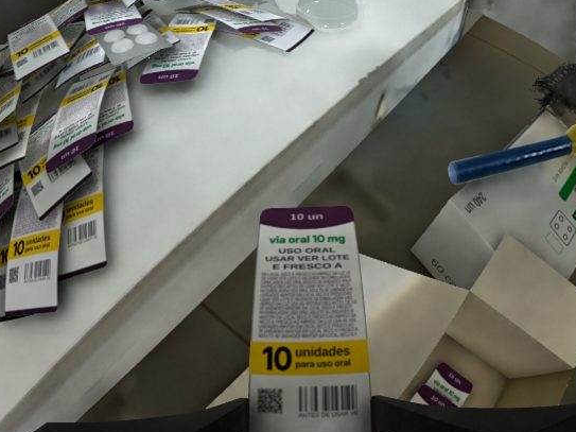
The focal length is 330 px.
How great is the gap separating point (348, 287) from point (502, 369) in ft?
0.722

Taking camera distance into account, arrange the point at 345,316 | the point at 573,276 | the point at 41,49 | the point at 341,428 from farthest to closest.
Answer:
the point at 573,276 > the point at 41,49 > the point at 345,316 > the point at 341,428

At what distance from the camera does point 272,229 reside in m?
0.140

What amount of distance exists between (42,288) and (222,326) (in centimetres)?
16.3

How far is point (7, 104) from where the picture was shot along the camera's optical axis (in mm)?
148

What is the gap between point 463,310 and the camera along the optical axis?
20.6cm

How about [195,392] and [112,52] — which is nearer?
[112,52]

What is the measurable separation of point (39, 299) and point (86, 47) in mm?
167

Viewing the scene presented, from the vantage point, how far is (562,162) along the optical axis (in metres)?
0.220

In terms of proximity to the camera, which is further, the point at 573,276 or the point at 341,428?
the point at 573,276

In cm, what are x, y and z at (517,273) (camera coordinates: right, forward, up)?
(14.7, 17.6, -4.0)

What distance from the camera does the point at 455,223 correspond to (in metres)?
0.216

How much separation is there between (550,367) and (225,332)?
0.847 feet

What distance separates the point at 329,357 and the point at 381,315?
11.2 centimetres

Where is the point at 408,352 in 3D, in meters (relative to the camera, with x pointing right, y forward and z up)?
(0.071, 0.176, -0.082)

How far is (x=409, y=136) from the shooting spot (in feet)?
1.168

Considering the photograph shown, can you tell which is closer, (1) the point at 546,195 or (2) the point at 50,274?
(2) the point at 50,274

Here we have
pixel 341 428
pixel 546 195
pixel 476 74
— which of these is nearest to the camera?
pixel 341 428

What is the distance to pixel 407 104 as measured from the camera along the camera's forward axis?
0.381 m

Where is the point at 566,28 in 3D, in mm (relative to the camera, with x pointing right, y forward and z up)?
(303, 223, 193)

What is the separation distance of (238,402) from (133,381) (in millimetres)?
219

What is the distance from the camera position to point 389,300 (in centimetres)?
21.3

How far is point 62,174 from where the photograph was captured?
0.510ft
